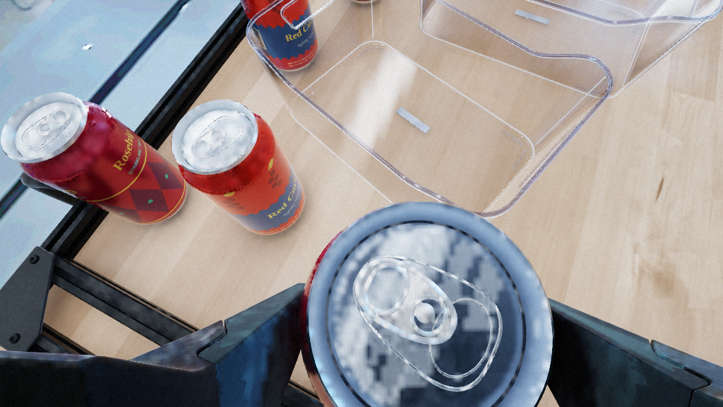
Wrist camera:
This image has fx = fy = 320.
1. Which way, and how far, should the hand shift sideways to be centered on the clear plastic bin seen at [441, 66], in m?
right: 0.050
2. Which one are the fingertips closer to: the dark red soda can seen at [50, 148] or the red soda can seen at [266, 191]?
red soda can
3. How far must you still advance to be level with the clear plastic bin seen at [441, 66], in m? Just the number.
0.272
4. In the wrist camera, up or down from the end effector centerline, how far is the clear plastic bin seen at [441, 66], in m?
up: 0.122
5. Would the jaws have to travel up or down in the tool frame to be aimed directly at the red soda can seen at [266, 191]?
up
